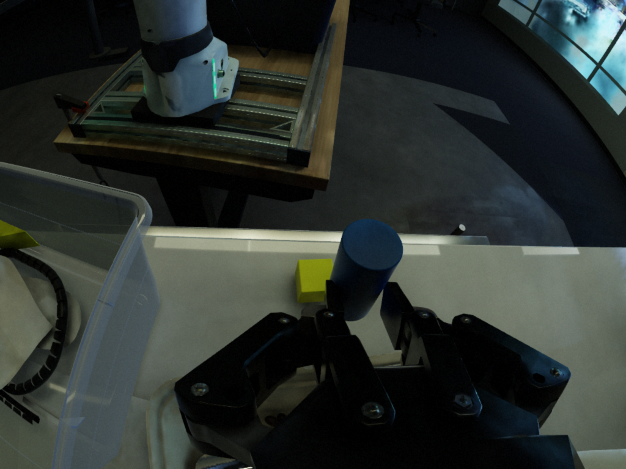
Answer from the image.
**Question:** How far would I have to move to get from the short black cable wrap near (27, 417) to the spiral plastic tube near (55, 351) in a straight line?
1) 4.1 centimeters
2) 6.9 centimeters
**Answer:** 2

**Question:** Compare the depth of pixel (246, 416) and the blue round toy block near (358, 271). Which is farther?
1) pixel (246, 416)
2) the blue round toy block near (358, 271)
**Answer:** 2

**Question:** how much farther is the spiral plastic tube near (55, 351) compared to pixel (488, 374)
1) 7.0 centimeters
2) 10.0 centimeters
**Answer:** 1

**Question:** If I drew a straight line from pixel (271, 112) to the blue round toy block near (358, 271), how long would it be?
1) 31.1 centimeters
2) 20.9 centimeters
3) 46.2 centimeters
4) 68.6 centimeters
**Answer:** 3

